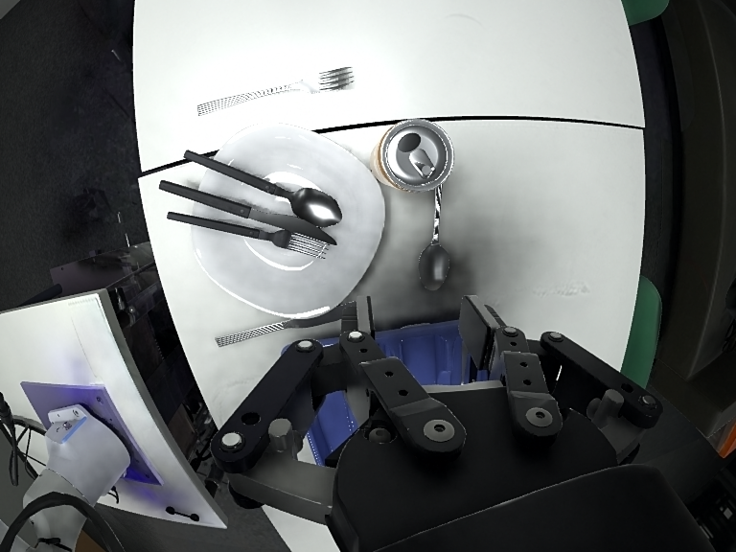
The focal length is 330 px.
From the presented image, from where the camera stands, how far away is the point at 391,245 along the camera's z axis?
0.399 m

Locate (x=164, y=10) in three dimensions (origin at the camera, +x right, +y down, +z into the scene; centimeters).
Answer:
(-27.4, -35.8, 28.2)

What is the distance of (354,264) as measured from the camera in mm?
369

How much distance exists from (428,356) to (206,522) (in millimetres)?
657

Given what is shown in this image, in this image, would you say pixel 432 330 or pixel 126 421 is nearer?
pixel 432 330

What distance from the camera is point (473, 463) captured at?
0.210 ft

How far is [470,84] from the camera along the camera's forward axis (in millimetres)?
342

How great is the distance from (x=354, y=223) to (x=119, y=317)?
433mm

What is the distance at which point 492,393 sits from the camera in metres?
0.088

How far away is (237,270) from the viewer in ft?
1.234

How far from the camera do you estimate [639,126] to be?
1.166ft

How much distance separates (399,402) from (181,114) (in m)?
0.421

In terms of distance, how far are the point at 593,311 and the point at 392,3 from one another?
0.529 meters

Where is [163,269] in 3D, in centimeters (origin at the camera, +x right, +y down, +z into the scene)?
(-28.1, -0.9, 39.5)

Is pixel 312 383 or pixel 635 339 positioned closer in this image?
pixel 312 383

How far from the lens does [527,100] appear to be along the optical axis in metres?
0.348

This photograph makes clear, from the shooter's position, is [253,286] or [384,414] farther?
[253,286]

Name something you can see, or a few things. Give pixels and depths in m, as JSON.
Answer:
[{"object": "knife", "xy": [306, 227], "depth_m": 0.369}, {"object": "orange drink can", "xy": [413, 150], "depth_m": 0.231}, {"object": "ribbed spoon", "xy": [439, 266], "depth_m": 0.407}, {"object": "white plate", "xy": [271, 276], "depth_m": 0.393}, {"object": "fork", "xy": [284, 238], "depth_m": 0.381}]
